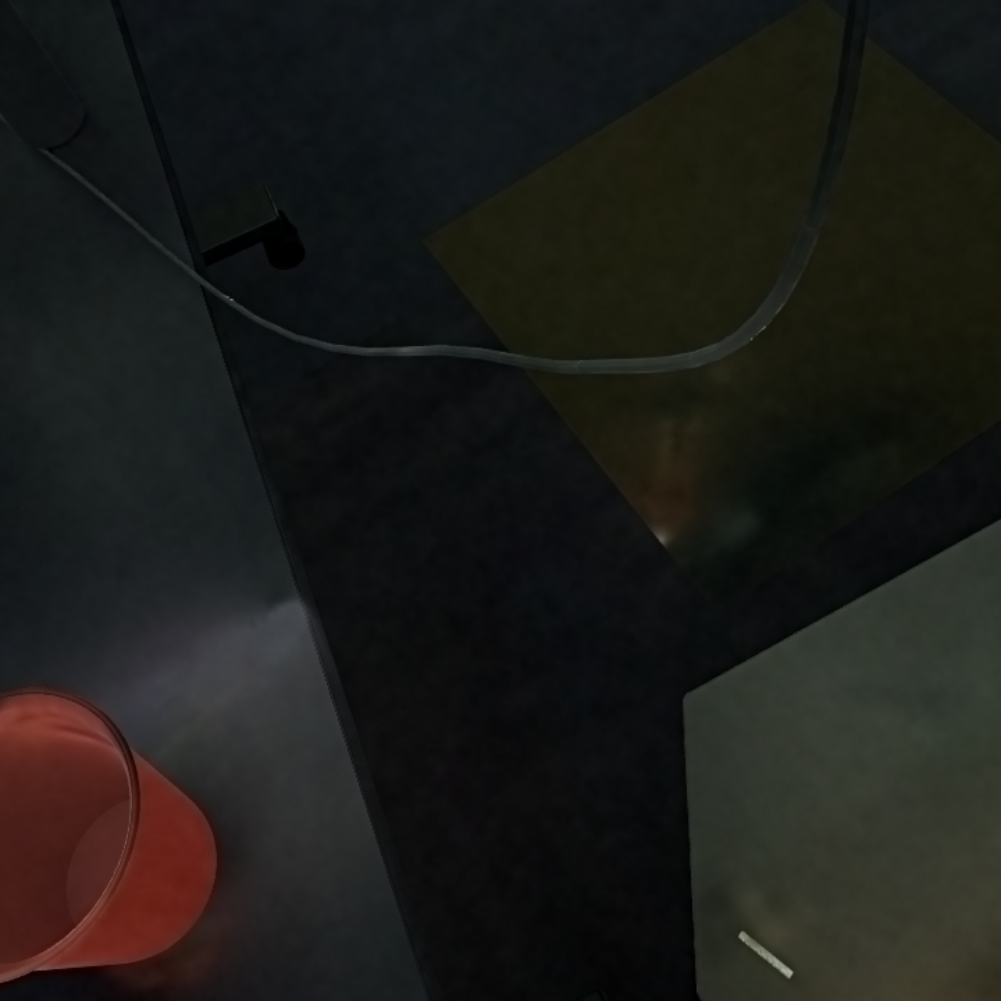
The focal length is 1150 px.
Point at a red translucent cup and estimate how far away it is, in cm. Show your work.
Pixel: (120, 869)
Edge pixels: (13, 689), (57, 968)
Apparent span = sqrt((57 - 13)**2 + (968 - 689)**2) = 282 px
True span ~ 7.8 cm
Depth = focal length * true span / apparent span = 1150 * 7.8 / 282 = 31.8 cm
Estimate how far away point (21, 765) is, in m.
0.355
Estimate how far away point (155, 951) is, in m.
0.362
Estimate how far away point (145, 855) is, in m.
0.319
